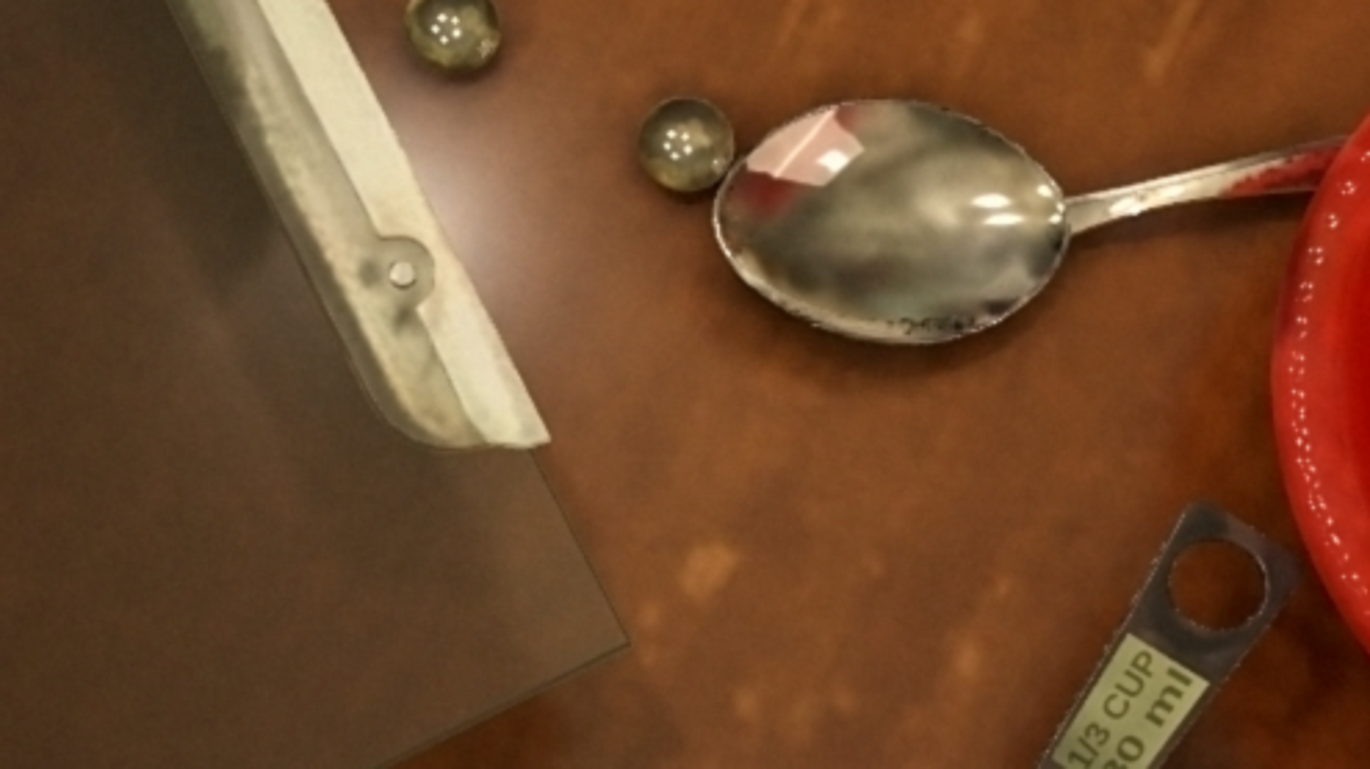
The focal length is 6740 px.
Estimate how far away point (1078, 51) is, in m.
1.193
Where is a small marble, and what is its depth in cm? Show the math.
Pixel: (455, 23)
Edge pixels: (404, 27), (500, 27)
Size in the image = 500 - 404 = 96 px
Physical size: about 1.7 cm
Depth = focal length * physical size / size in the image = 6740 * 1.7 / 96 = 119.4 cm
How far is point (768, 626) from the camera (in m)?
1.152
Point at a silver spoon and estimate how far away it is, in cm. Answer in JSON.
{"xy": [862, 258], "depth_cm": 117.0}
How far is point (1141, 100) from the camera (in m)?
1.193
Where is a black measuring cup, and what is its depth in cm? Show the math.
Pixel: (1136, 687)
Edge pixels: (1115, 631), (1217, 690)
Size in the image = sqrt((1217 - 1115)^2 + (690 - 631)^2) = 118 px
Physical size: about 2.0 cm
Depth = focal length * physical size / size in the image = 6740 * 2.0 / 118 = 114.2 cm
